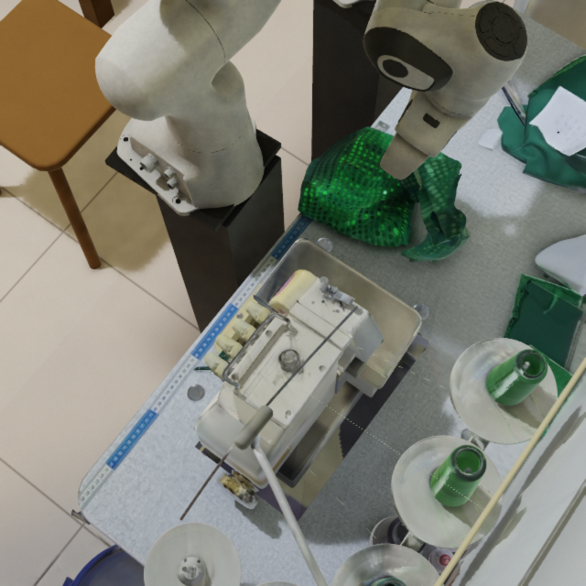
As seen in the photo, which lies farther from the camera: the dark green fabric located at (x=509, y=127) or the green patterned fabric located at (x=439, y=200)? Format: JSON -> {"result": "dark green fabric"}
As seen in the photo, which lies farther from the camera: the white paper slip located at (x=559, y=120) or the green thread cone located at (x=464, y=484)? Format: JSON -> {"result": "white paper slip"}
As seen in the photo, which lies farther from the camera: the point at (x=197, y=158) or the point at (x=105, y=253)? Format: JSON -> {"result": "point at (x=105, y=253)"}
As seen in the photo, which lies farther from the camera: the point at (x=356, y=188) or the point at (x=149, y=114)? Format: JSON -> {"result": "point at (x=356, y=188)"}
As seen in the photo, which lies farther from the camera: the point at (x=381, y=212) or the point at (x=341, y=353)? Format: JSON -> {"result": "point at (x=381, y=212)"}
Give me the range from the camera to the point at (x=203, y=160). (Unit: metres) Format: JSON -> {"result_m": 1.29}
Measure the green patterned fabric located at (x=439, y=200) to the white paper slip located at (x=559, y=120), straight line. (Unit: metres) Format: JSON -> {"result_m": 0.32}
